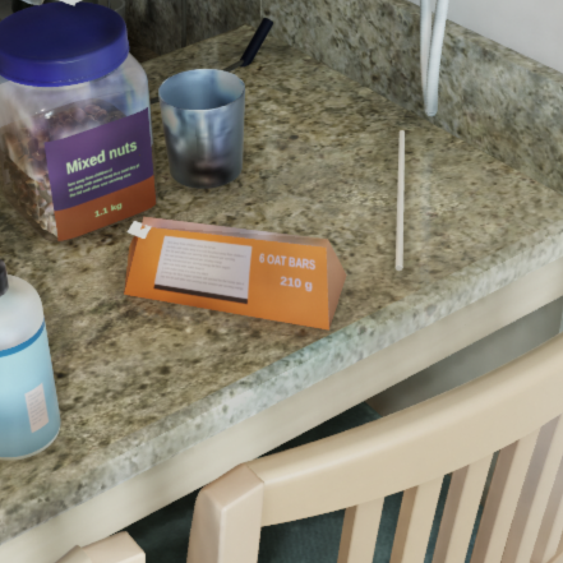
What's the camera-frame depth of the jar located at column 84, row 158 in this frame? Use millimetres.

1069

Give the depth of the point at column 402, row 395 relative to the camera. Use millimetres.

1484

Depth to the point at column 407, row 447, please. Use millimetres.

819

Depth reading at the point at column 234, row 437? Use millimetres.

999

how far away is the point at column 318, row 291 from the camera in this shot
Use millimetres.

1016

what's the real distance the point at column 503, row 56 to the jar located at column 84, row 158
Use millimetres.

378

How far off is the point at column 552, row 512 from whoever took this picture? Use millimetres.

1082

